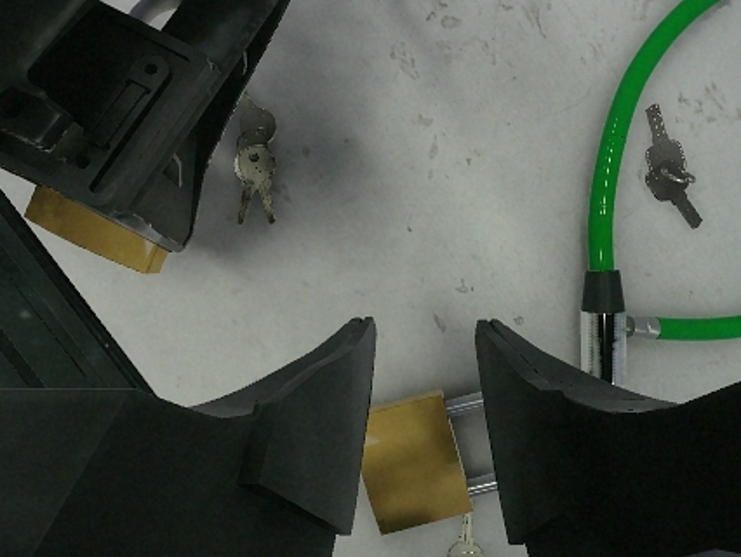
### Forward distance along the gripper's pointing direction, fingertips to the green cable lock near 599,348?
2.2 centimeters.

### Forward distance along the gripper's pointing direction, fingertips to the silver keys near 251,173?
10.3 centimeters.

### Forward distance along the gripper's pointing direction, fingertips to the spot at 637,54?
14.4 centimeters.

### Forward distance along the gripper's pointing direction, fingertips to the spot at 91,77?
2.5 centimeters.

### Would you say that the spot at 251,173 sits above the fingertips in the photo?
Yes.

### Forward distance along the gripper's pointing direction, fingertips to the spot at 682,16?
15.5 centimeters.

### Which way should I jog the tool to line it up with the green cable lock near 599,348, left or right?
Right.

